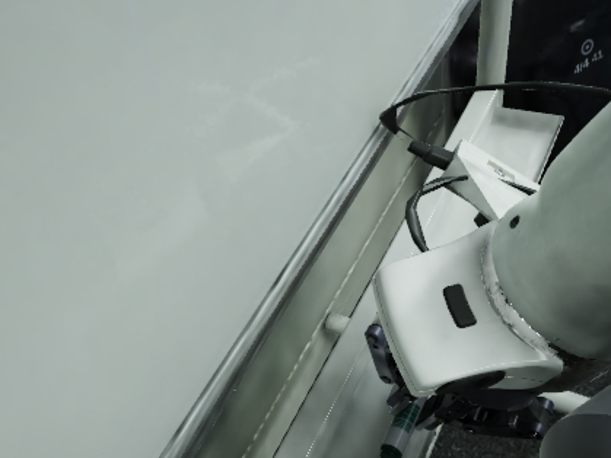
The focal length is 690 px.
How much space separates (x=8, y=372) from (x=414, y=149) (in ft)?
0.925

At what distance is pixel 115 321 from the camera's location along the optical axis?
0.245 meters

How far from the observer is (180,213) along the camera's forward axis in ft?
0.871

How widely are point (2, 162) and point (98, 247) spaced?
0.163 ft

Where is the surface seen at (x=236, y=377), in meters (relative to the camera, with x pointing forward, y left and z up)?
(0.329, 0.033, -0.071)

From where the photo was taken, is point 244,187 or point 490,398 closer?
point 244,187

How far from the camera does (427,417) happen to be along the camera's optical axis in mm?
482

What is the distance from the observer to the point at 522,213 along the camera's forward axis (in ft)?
1.025

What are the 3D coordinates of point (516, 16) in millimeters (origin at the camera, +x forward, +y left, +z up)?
(1215, -369, 370)

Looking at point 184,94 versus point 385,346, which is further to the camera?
point 385,346

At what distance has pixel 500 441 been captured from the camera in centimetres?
121.0

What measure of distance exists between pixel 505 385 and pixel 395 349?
0.058 meters

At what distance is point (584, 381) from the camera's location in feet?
1.089

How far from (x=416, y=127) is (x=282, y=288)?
49.79 inches

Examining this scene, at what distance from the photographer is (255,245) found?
12.79 inches

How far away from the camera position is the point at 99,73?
0.699 ft

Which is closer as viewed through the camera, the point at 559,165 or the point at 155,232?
the point at 155,232

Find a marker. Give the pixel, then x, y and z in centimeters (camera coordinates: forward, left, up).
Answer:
(403, 426), at (49.3, -7.0, -14.2)
